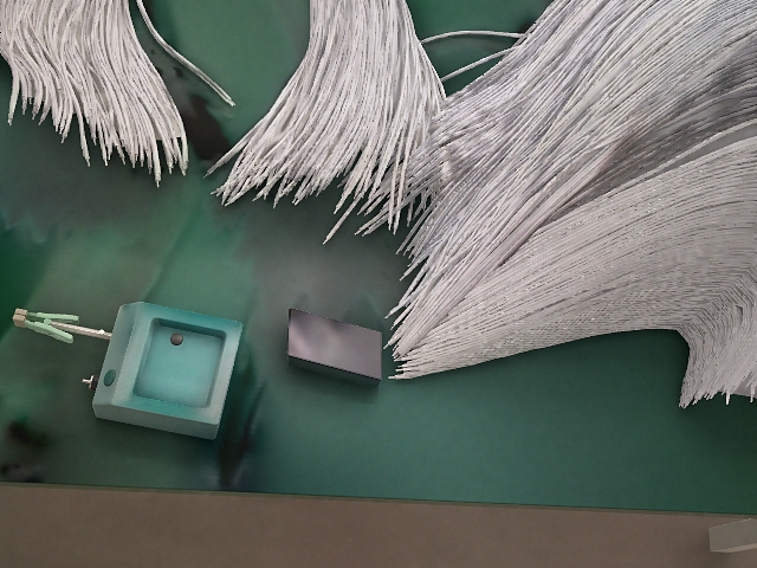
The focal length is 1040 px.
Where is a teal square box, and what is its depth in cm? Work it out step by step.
Position in the image: (163, 352)
Opposite edges: (108, 419), (131, 302)
Size in pixels = sqrt((131 - 108)^2 + (419 - 302)^2) = 119 px
Real size ≈ 10.6 cm
Depth = focal length * real size / size in pixels = 1040 * 10.6 / 119 = 92.6 cm
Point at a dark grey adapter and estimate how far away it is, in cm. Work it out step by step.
Position in the image: (304, 343)
Opposite edges: (287, 335), (381, 360)
Size in pixels = sqrt((381 - 287)^2 + (360 - 335)^2) = 97 px
Real size ≈ 9.0 cm
Depth = focal length * real size / size in pixels = 1040 * 9.0 / 97 = 96.5 cm
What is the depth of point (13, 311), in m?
0.961
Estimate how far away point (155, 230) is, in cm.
101.0
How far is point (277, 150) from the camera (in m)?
1.056
